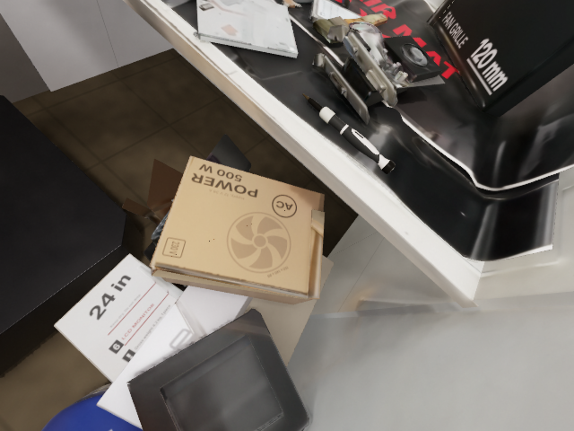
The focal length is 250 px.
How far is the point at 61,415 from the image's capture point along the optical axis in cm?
49.3

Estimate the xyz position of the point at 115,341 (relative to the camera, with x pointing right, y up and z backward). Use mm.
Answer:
(-330, -242, -475)

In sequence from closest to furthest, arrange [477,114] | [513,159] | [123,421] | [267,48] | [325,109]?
[325,109] < [267,48] < [513,159] < [477,114] < [123,421]

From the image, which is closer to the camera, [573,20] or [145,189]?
[573,20]

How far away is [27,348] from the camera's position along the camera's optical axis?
2.077 feet

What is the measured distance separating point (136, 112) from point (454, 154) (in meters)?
1.18

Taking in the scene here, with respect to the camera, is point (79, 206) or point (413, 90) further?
point (79, 206)

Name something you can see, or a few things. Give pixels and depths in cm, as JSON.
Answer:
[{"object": "metal bracket assembly", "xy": [353, 83], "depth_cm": 32.8}, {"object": "black electronic component", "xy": [393, 63], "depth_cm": 32.7}, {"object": "brown cardboard box", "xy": [282, 256], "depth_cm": 36.9}]

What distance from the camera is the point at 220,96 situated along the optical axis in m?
1.23

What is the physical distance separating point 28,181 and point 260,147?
2.642 ft

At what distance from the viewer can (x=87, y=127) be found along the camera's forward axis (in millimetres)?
969

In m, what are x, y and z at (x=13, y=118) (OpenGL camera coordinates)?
(-0.738, 0.260, -0.667)

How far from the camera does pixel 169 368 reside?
334 millimetres

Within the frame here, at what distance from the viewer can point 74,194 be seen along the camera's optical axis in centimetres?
64.2

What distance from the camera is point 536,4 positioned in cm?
35.5

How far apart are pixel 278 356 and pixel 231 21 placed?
18.46 inches

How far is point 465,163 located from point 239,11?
37.1 centimetres

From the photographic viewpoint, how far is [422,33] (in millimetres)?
491
